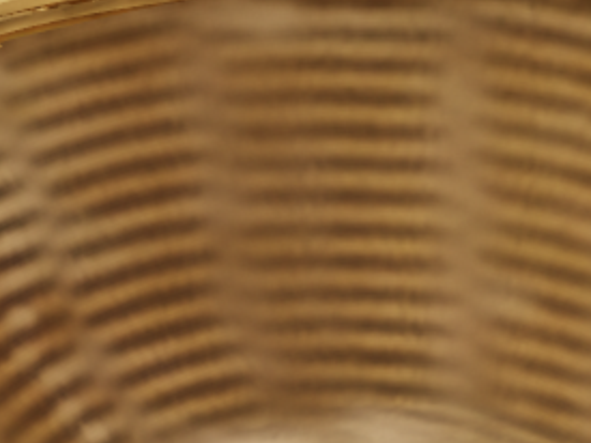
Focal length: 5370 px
Measure the point at (x=510, y=125) to the point at (x=510, y=366), straight line. Answer in inches. Just the number. 1.3
Could you estimate how far the point at (x=510, y=366) is from the camera? Answer in inches. Just the number. 27.0
What's the camera depth reading for the point at (x=383, y=106)? Answer in inches. Just the number. 27.6
Give me the depth of the point at (x=501, y=394). Answer in inches. Just the number. 26.9
Give me the range from the camera to the point at (x=211, y=203). Answer in inches. Just the number. 27.4
What's the depth to the point at (x=536, y=244)? Answer in inches. Just the number. 27.2
Next, the distance between the point at (x=235, y=52) and the point at (x=501, y=394). Answer in inches. Just the number. 2.3
Less than 60 in between the lens and the point at (x=510, y=125)? Yes
